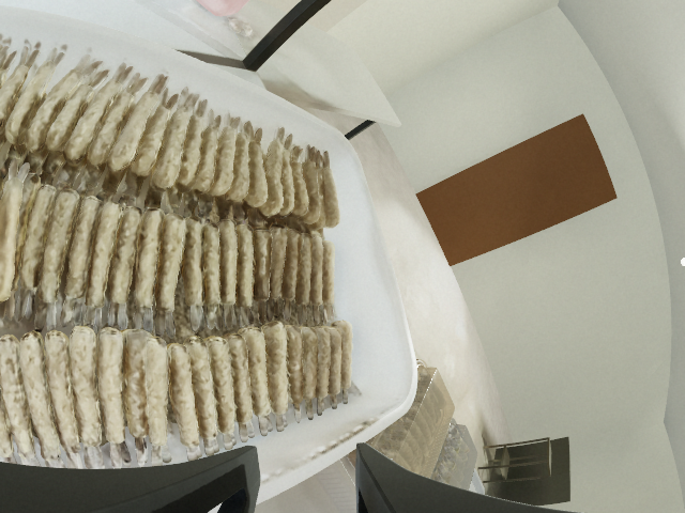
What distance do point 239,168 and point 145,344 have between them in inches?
6.22

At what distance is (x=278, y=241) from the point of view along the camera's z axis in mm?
267

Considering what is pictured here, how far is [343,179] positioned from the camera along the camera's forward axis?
1.128ft

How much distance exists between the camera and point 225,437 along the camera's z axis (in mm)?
176

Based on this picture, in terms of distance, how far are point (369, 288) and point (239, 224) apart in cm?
14.9

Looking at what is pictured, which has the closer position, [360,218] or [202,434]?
[202,434]

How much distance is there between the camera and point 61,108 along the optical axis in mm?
122

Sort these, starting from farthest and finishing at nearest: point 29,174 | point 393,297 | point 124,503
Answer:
point 393,297, point 29,174, point 124,503

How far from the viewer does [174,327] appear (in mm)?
184

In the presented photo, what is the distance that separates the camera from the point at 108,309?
154mm

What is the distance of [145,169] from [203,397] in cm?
16.1

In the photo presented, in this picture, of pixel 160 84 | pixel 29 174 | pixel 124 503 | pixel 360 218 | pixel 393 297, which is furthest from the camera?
pixel 360 218

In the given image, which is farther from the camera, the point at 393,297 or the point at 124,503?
the point at 393,297

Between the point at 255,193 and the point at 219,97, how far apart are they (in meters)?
0.10

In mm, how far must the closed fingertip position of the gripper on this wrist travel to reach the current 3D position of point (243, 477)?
21

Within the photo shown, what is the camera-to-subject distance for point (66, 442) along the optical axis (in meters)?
0.09

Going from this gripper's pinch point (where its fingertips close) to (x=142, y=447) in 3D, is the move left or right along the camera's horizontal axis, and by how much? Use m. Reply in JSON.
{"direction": "left", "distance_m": 0.114}

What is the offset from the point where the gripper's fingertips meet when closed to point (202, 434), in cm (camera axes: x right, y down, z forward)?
(-8.6, 6.3, 9.3)

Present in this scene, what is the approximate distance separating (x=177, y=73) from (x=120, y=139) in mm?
79

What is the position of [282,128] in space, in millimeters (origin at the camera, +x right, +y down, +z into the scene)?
(-62, -131, 281)

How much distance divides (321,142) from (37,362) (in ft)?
1.10

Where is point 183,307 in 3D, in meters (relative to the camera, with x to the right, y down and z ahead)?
(-0.120, 0.038, 0.200)

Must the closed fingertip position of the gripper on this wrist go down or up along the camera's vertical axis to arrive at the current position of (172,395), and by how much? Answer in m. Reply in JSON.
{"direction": "down", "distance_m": 0.031}

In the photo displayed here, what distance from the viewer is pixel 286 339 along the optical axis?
0.788ft

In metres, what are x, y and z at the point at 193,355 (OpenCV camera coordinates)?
(-0.100, 0.066, 0.174)

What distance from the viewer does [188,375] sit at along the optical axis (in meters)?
0.16
